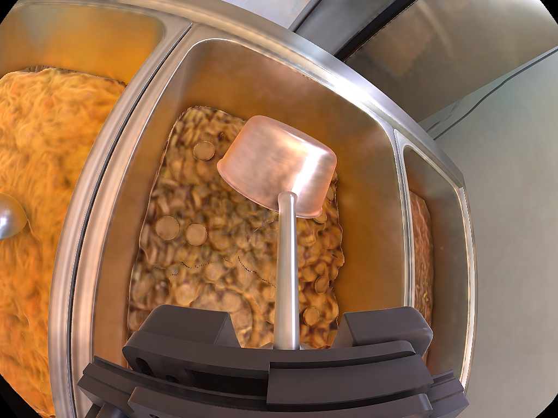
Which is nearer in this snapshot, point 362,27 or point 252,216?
point 252,216

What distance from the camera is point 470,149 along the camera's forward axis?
713mm

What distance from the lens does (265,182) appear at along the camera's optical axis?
0.194m

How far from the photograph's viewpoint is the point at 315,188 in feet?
0.682

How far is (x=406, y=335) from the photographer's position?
0.038 meters

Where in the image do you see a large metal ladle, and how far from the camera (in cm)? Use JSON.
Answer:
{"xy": [296, 160], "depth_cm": 19.0}

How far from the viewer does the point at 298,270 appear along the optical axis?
0.322 m

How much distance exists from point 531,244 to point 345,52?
0.884 m

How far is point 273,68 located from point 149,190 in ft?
0.701

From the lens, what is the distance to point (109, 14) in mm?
149

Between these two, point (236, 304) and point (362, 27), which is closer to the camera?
point (236, 304)

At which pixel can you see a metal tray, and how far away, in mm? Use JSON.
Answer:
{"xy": [113, 39], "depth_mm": 184}

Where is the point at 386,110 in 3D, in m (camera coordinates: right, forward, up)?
(0.174, 0.321, 0.159)

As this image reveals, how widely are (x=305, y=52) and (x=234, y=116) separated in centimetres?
14.7

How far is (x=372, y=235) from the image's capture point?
0.308 meters

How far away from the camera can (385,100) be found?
0.333m

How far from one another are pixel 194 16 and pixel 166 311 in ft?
0.966

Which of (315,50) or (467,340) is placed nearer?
(315,50)

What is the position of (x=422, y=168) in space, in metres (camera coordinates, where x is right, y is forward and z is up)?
(0.297, 0.408, 0.084)
